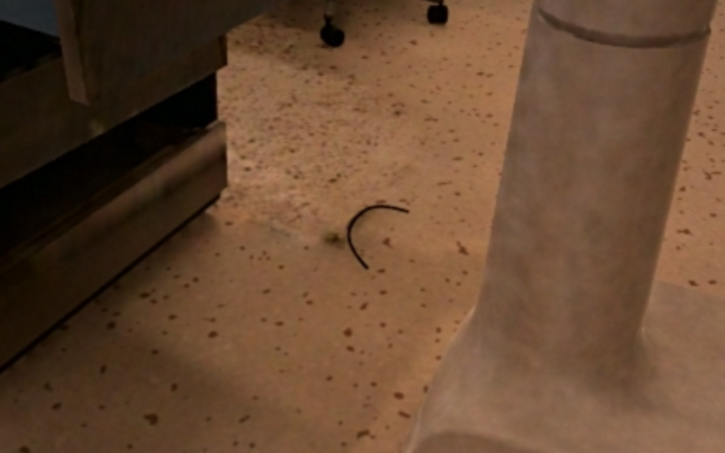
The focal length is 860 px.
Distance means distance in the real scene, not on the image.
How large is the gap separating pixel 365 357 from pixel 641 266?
22.18 inches

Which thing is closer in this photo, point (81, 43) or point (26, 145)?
point (81, 43)

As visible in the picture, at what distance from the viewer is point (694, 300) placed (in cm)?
104.6

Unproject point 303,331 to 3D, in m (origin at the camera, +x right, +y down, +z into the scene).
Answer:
(-0.092, 0.164, 1.350)

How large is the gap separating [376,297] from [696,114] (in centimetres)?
107.9

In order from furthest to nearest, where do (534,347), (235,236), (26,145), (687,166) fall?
1. (687,166)
2. (235,236)
3. (26,145)
4. (534,347)

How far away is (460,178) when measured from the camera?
1.762 meters

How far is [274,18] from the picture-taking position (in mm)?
2410

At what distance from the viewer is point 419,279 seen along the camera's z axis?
147.7 centimetres

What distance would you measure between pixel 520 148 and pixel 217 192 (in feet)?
2.680

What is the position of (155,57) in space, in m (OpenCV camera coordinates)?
(-0.186, -0.152, 0.771)

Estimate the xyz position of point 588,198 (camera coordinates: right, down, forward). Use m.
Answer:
(0.205, -0.025, 0.786)

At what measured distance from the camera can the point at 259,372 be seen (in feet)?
4.164

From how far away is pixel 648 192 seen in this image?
0.787 m

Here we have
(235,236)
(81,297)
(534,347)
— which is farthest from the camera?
(235,236)

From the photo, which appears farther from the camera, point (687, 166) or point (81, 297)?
point (687, 166)

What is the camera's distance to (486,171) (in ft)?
5.877

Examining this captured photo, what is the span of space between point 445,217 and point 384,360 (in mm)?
416

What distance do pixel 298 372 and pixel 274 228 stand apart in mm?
373

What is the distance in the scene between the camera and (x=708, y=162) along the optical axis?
6.177ft

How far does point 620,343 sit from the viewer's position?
0.889 m

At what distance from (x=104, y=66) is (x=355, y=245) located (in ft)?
2.870
